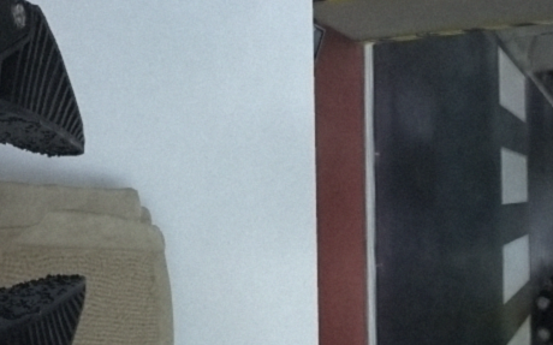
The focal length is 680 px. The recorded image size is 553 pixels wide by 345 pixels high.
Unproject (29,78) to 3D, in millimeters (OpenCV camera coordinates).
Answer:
(-56, -21, 154)

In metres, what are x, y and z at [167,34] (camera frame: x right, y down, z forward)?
(-0.058, -0.074, 0.362)

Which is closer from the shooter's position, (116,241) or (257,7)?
(116,241)

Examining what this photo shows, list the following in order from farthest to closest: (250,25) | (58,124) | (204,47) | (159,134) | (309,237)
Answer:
(309,237) → (250,25) → (204,47) → (159,134) → (58,124)

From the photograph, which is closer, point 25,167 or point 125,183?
point 25,167

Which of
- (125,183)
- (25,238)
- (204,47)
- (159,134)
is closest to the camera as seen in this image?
(25,238)

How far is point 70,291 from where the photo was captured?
0.179 m

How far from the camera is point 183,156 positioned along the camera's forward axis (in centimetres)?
37.2

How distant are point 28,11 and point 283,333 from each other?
0.356 m

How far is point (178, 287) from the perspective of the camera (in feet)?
1.198

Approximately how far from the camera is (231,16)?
42.1cm

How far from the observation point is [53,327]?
167 millimetres

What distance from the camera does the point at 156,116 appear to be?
1.156 feet

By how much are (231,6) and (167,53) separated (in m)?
0.077

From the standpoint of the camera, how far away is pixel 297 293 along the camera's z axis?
1.615ft

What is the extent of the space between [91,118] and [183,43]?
0.281 feet

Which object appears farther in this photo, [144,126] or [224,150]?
[224,150]

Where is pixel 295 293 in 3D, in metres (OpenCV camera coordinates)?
(0.013, 0.088, 0.489)

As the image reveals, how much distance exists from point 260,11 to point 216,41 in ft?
0.202

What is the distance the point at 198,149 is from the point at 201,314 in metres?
0.093

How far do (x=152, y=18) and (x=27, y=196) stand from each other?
13.7cm

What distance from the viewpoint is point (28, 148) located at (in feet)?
0.624

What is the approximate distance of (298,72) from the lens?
1.652 feet
